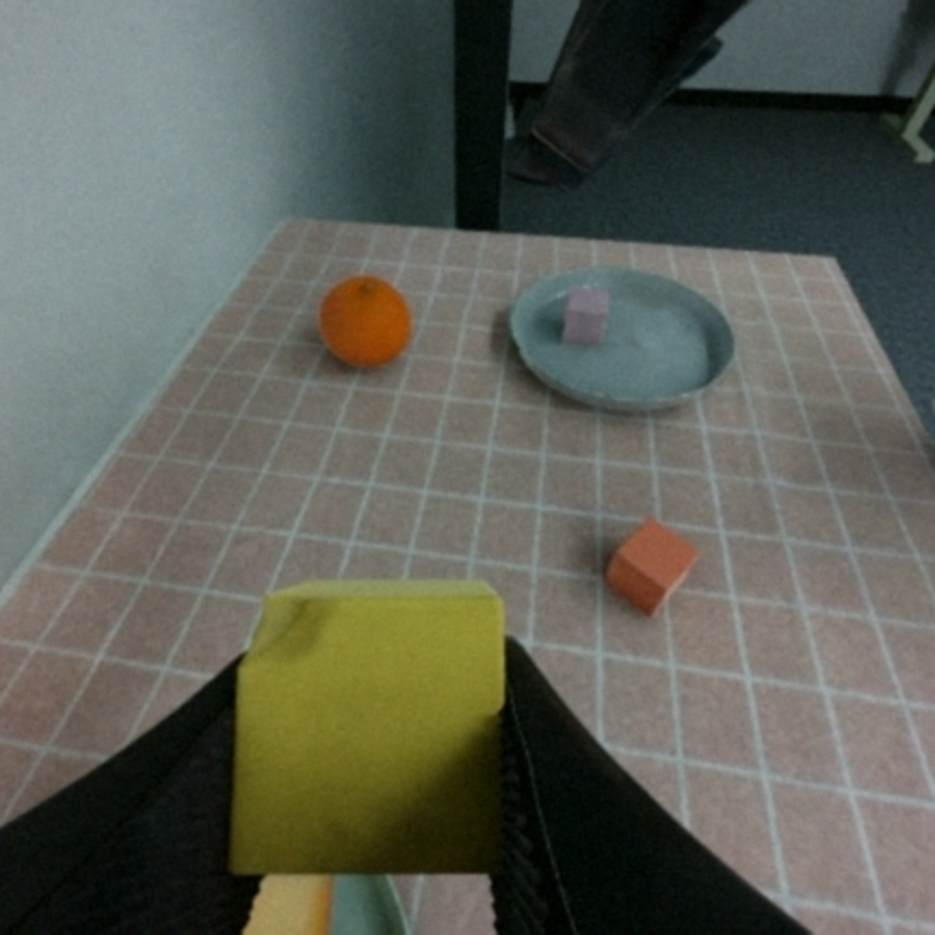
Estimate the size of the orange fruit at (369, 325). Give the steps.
Real size: about 7.2 cm
Opposite edges: (332, 288), (398, 354)
Size in the image = sqrt((398 - 332)^2 + (354 - 288)^2) = 93 px
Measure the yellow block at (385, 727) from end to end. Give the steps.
Real size: about 3.3 cm
Opposite edges: (235, 727), (497, 727)
Size in the image = 497 - 235 = 262 px
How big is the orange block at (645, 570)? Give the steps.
Real size: about 4.7 cm
Opposite edges: (624, 597), (675, 534)
Size in the image = sqrt((675 - 624)^2 + (597 - 534)^2) = 81 px
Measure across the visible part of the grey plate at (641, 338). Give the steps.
Real size: about 18.2 cm
Opposite edges: (510, 327), (735, 349)
Size in the image = sqrt((735 - 510)^2 + (349 - 327)^2) = 226 px
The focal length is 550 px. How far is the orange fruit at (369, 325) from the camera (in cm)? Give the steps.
Depth = focal length * real size / size in the image = 550 * 7.2 / 93 = 42.6 cm
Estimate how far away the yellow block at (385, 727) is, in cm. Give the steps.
Depth = focal length * real size / size in the image = 550 * 3.3 / 262 = 6.9 cm
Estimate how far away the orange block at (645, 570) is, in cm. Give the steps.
Depth = focal length * real size / size in the image = 550 * 4.7 / 81 = 31.9 cm
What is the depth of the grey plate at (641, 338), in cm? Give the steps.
Depth = focal length * real size / size in the image = 550 * 18.2 / 226 = 44.3 cm
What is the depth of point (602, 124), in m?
0.150
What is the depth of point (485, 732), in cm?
6.8
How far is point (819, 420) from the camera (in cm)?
41.3
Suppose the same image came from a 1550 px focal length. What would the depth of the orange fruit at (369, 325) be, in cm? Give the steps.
Depth = focal length * real size / size in the image = 1550 * 7.2 / 93 = 120.0 cm
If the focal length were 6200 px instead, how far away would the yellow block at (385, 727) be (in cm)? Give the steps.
Depth = focal length * real size / size in the image = 6200 * 3.3 / 262 = 78.1 cm
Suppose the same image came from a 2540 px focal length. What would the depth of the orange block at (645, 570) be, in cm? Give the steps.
Depth = focal length * real size / size in the image = 2540 * 4.7 / 81 = 147.4 cm
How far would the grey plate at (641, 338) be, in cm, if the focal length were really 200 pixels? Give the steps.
Depth = focal length * real size / size in the image = 200 * 18.2 / 226 = 16.1 cm
